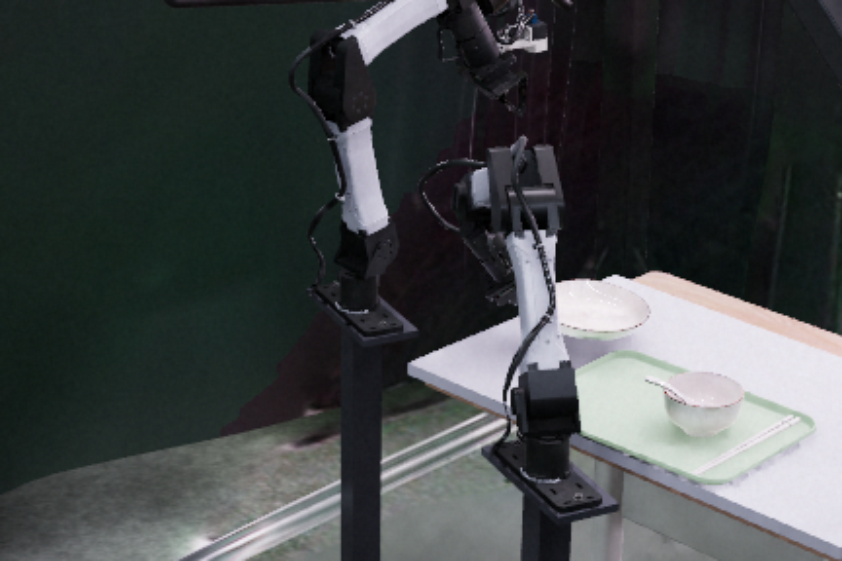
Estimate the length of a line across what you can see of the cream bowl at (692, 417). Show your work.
Real span ≈ 11.0 cm
Edge pixels: (665, 405), (742, 405)
Span in the image = 742 − 665 = 77 px
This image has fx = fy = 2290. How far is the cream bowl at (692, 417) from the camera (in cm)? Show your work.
Depth = focal length × real span / span in the image = 2290 × 11.0 / 77 = 327.1 cm
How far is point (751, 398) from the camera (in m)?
3.40
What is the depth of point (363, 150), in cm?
352.1
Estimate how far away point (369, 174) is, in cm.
354.5
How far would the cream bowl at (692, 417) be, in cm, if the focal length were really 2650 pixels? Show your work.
Depth = focal length × real span / span in the image = 2650 × 11.0 / 77 = 378.6 cm
